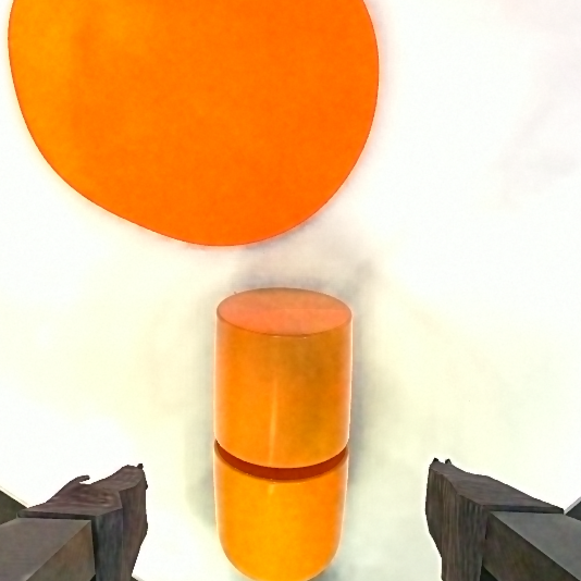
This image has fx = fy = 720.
distance from camera to the orange cylinder at (297, 382) (inches) = 7
range to the orange dough at (238, 103) (inches) = 7
depth reading for pixel (460, 5) (inches) = 7
pixel (325, 555) ↔ the orange cylinder at (297, 382) distance (inches) = 2
farther object (pixel (147, 403) | pixel (478, 526)) = pixel (147, 403)
